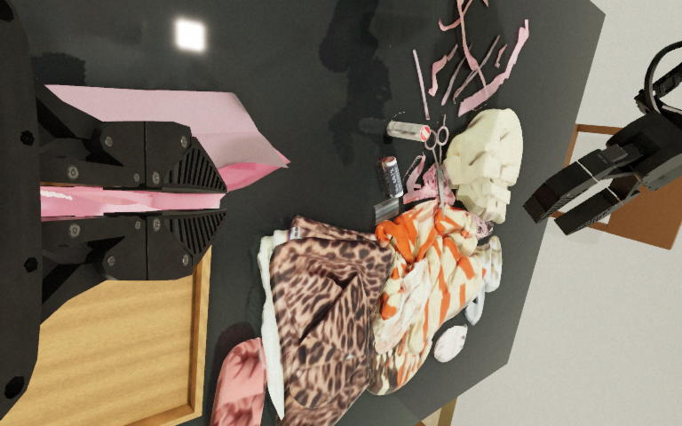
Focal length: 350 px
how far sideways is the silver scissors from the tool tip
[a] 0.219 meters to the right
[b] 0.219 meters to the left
a
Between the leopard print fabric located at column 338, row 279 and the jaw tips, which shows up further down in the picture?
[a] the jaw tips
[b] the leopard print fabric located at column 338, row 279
b
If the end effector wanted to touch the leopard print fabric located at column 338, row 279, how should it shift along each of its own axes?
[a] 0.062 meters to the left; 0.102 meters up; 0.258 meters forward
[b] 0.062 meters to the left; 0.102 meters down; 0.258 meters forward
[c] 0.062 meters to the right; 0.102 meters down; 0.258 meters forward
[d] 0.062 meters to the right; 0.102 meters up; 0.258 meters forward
c
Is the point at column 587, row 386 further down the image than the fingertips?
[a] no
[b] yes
b
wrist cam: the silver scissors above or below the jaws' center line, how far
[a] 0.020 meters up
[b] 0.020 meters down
a
